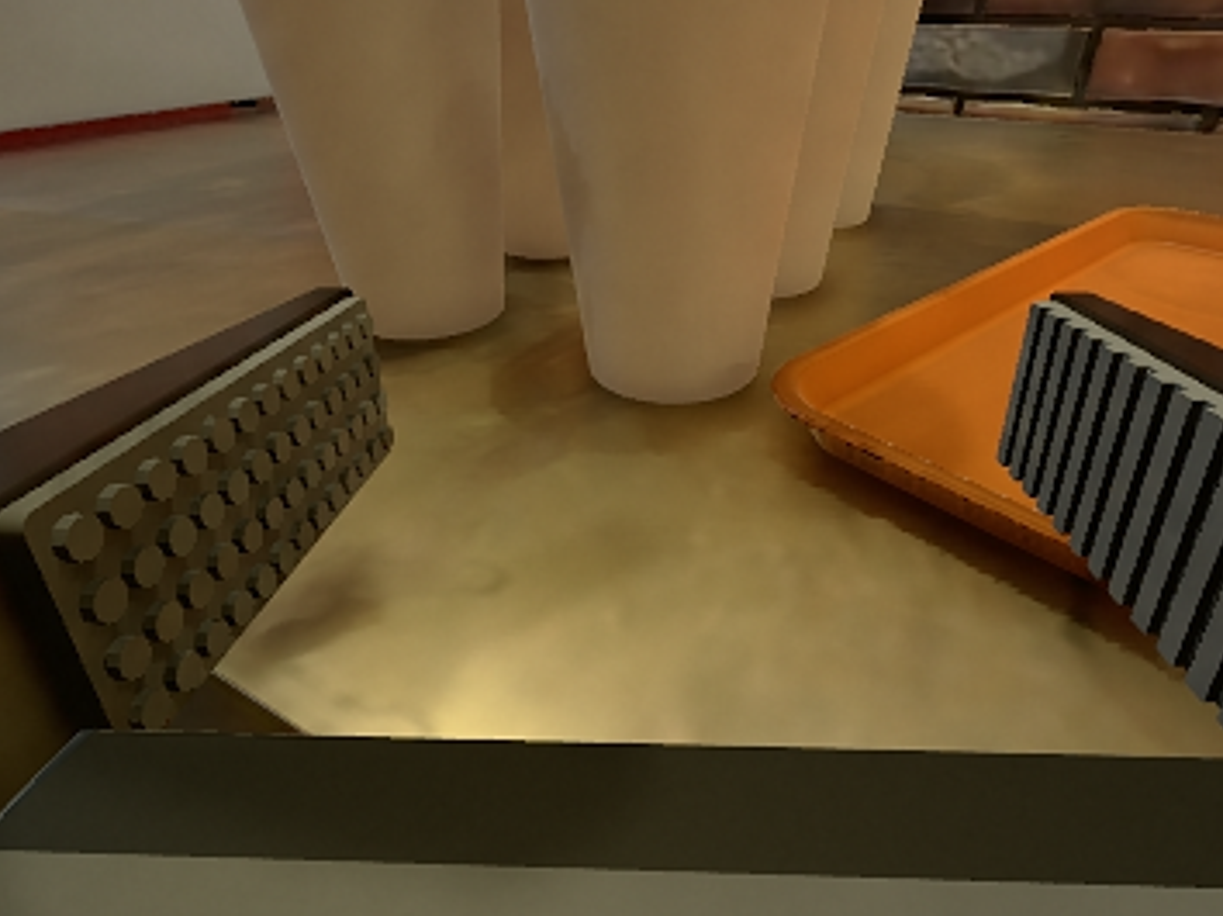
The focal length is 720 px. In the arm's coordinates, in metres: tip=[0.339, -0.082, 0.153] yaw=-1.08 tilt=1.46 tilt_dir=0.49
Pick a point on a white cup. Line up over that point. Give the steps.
White cup: pixel (637, 143)
Where the gripper would land: (685, 665)
Offset right in the picture ≈ -0.014 m
Offset up in the picture ≈ 0.099 m
Picture right, in the arm's axes = (cos(yaw), sin(yaw)) = (cos(-1.08), sin(-1.08)) = (0.471, -0.882)
Picture up, in the arm's axes = (-sin(yaw), cos(yaw)) = (0.882, 0.471)
Move = offset right × picture right + offset up × picture up = -0.014 × (0.471, -0.882) + 0.099 × (0.882, 0.471) = (0.081, 0.059) m
Goal = tip + move = (0.339, -0.082) + (0.081, 0.059) = (0.420, -0.023) m
Length of the move = √(0.081² + 0.059²) = 0.100 m
Lined up to begin with (within 0.02 m)? 0.100 ≥ 0.02, so no
